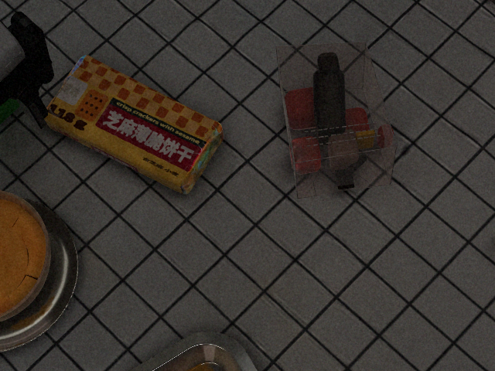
larger object among the yellow snack package and the clear plastic box?
Answer:
The yellow snack package
Width across the clear plastic box, please.
Answer:
Approx. 8.2 cm
gripper aperture needed for the yellow snack package?
Answer:
Approx. 7.4 cm
Give the depth of the yellow snack package relative to the camera.
Answer:
Approx. 85.0 cm
